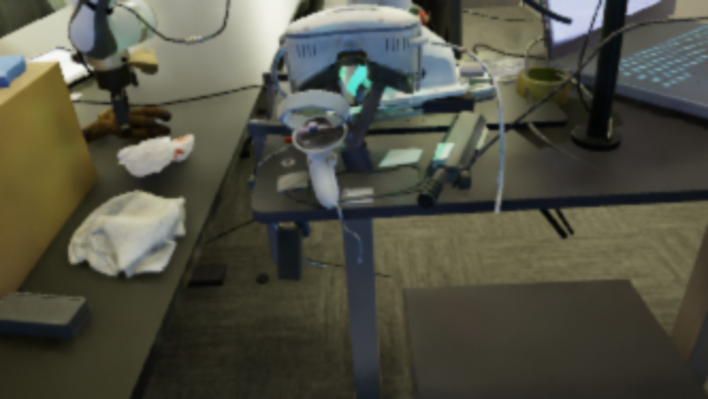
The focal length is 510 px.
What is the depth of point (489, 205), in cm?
67.0
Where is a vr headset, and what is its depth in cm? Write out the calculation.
Location: (335, 33)
Edges: (275, 55), (422, 55)
Size in pixels = 422 - 275 = 147 px
Physical size ~ 19.9 cm
Depth = focal length * physical size / size in pixels = 510 * 19.9 / 147 = 69.0 cm
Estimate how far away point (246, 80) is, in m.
1.573
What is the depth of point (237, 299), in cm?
176.2
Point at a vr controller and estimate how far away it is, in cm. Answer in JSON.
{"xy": [312, 141], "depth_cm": 66.4}
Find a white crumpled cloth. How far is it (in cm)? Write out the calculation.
Location: (141, 237)
Edges: (74, 234), (184, 234)
Size in pixels = 184 - 74 = 110 px
Physical size ~ 19.0 cm
Depth = focal length * physical size / size in pixels = 510 * 19.0 / 110 = 88.1 cm
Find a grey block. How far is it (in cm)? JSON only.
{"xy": [9, 310], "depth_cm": 72.2}
